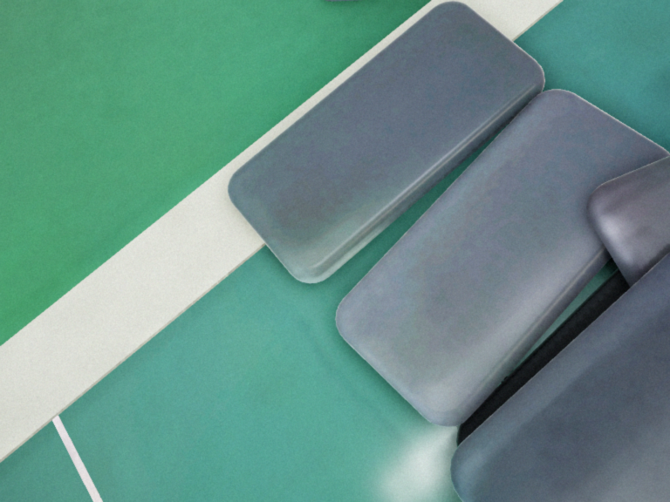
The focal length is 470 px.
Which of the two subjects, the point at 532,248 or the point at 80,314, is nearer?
the point at 532,248

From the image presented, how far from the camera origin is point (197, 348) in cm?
16.8

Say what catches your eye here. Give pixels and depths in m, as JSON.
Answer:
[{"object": "dark grey slab", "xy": [473, 301], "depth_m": 0.150}]

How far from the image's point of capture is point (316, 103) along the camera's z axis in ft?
0.614

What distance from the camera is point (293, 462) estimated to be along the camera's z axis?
0.152 metres

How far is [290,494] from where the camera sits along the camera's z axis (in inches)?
5.88

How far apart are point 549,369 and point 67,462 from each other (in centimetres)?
16.2

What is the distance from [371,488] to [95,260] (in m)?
0.136

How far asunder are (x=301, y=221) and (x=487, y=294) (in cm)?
6.7

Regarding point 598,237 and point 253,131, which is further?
point 253,131

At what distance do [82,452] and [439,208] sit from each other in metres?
0.151

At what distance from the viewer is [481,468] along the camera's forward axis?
0.410ft

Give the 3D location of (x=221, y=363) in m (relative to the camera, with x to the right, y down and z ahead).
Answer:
(-0.040, 0.040, 0.165)

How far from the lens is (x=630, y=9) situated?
7.02 inches

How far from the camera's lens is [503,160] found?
0.162 metres

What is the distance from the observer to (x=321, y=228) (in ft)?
0.543

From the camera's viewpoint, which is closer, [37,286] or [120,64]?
[37,286]

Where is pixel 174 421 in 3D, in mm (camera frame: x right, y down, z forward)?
(-55, 59, 162)
